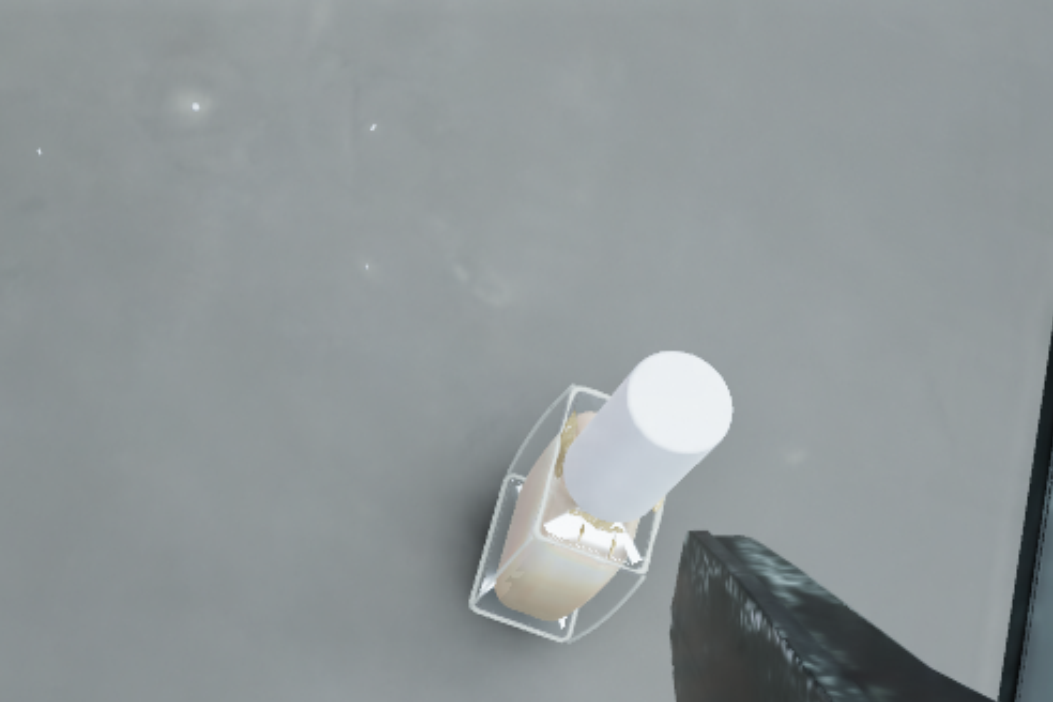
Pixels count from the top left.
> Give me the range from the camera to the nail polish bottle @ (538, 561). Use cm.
28.0 centimeters
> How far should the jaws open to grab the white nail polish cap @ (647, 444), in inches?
0.6 inches
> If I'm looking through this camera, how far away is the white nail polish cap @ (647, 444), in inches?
9.9 inches
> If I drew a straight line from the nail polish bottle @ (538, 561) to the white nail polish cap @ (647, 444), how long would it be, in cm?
3.5 centimeters
